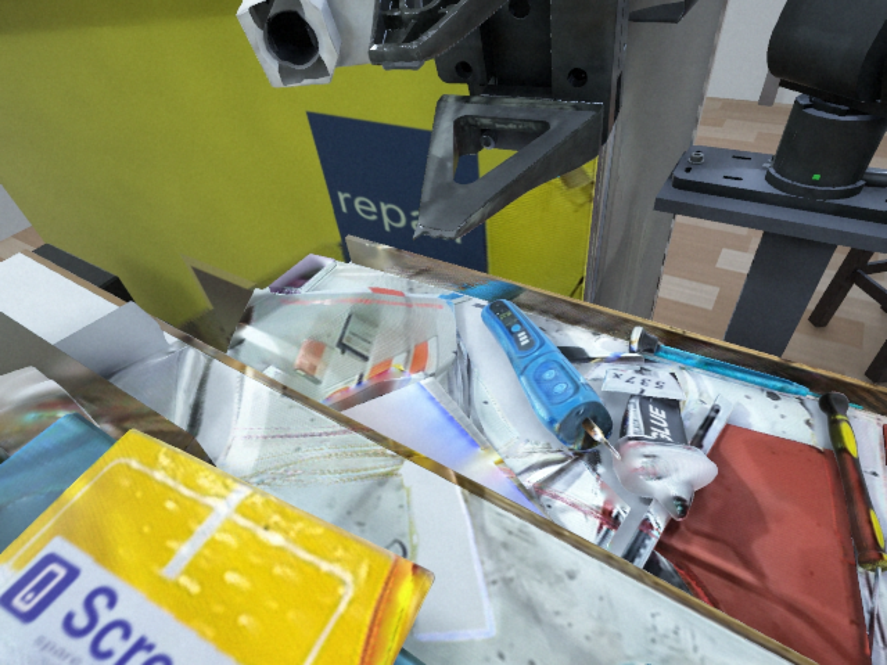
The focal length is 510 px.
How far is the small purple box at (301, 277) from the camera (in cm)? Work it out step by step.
Real size: about 5.0 cm
Opposite edges: (281, 293), (327, 257)
Apparent size = sqrt((327 - 281)^2 + (293 - 257)^2) = 58 px
Depth = focal length * real size / apparent size = 510 * 5.0 / 58 = 44.0 cm
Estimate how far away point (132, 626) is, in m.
0.097
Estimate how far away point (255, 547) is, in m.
0.107
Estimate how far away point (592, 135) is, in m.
0.176
